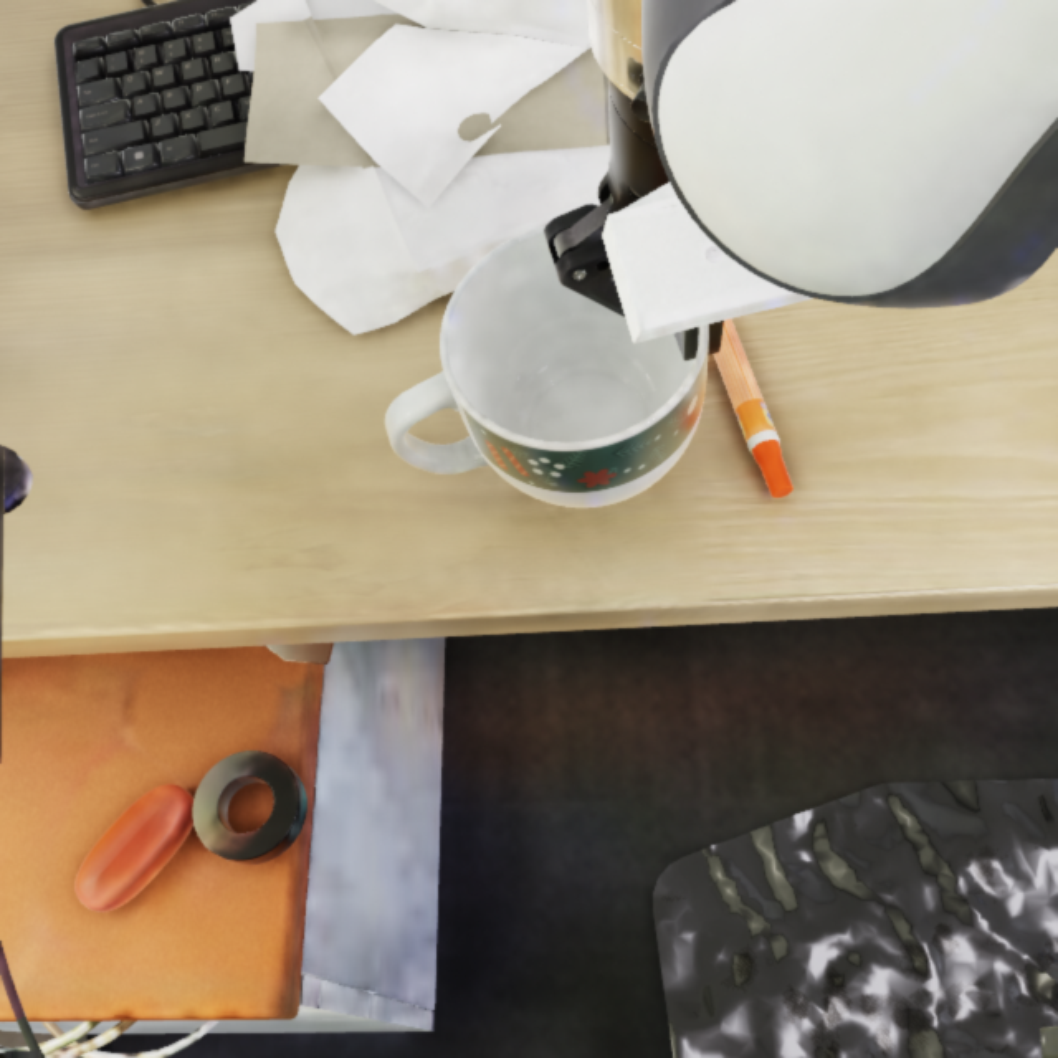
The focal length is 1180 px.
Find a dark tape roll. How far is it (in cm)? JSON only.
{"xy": [295, 804], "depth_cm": 70.4}
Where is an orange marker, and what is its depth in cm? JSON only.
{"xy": [734, 371], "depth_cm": 62.5}
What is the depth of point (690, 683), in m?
1.30
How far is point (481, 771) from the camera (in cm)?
128.5
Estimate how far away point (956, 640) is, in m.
1.30
